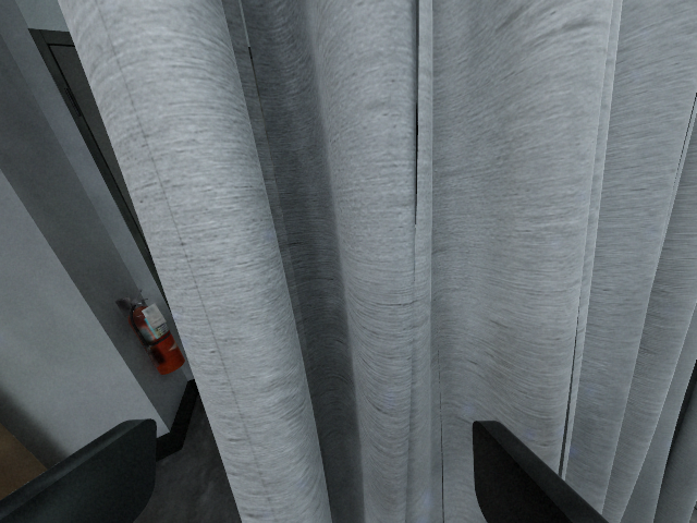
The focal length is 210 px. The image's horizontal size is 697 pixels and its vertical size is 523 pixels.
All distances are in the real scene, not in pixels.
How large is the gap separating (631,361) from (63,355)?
1833mm

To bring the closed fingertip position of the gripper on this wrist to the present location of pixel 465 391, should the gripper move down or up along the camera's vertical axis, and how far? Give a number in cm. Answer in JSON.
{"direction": "down", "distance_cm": 10.5}

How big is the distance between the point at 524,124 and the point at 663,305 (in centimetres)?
45.4

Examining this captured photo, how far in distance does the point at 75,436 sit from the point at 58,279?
81.2cm

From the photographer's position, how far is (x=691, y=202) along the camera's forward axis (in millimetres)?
288

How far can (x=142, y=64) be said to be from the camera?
0.104 m

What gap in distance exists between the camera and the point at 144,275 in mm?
1307

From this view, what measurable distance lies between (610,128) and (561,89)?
234 mm

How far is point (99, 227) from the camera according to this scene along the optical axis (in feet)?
3.753

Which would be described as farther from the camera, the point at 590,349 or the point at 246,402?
the point at 590,349

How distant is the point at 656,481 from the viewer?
0.526m

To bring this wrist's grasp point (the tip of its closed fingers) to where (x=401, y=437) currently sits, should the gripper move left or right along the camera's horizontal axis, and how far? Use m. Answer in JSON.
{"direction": "right", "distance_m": 0.055}

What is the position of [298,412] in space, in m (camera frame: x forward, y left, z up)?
(0.176, 0.042, -0.128)

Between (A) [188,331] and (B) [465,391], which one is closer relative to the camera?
(A) [188,331]

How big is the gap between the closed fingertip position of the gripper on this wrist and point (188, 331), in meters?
0.132

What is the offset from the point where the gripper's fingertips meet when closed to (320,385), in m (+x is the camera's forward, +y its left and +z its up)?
(0.247, 0.033, -0.136)

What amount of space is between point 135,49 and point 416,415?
307 millimetres

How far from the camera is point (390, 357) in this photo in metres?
0.156

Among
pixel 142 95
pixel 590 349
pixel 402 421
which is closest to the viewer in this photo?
pixel 142 95

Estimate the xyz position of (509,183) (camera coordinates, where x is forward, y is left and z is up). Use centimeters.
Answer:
(15.6, -12.0, 5.8)

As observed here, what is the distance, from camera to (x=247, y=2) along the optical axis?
0.617 ft

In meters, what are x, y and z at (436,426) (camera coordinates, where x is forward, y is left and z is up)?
(0.261, -0.110, -0.206)

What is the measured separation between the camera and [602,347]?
307mm

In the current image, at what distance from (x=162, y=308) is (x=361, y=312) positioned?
1.771 m

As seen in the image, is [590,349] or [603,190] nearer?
[603,190]

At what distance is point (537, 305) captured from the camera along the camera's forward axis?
0.542 feet

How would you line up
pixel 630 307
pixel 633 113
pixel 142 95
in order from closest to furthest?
pixel 142 95 < pixel 633 113 < pixel 630 307
